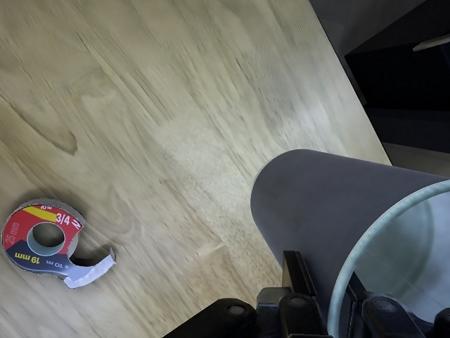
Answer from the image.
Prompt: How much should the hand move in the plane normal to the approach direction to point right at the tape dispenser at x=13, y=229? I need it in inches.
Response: 8.3 in left, then 1.5 in down

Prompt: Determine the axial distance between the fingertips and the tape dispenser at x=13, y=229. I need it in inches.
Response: 5.9 in

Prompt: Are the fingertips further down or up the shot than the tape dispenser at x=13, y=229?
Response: down

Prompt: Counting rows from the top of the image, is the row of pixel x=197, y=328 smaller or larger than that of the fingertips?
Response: larger

